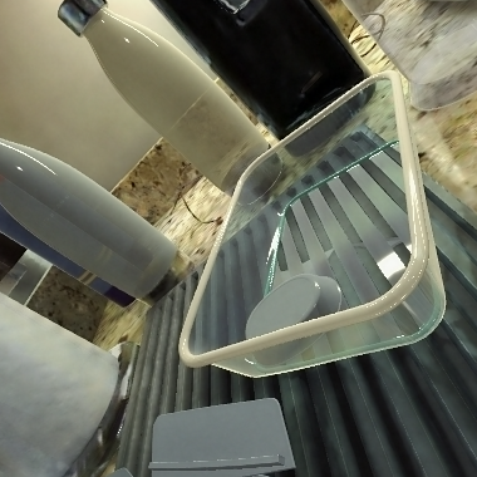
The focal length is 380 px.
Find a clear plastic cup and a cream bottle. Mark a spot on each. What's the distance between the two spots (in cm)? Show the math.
Clear plastic cup: at (429, 4), depth ≈ 25.9 cm
Cream bottle: at (227, 143), depth ≈ 42.0 cm
Difference across the image ≈ 16.0 cm
Depth difference = 42.0 − 25.9 = 16.1 cm
Straight-line distance = √(difference across the image² + depth difference²) = √(16.0² + 16.1²) = 22.7 cm
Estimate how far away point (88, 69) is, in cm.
63.4
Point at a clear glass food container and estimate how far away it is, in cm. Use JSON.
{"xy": [240, 254], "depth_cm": 29.8}
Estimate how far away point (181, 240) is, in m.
0.579
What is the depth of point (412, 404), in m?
0.162
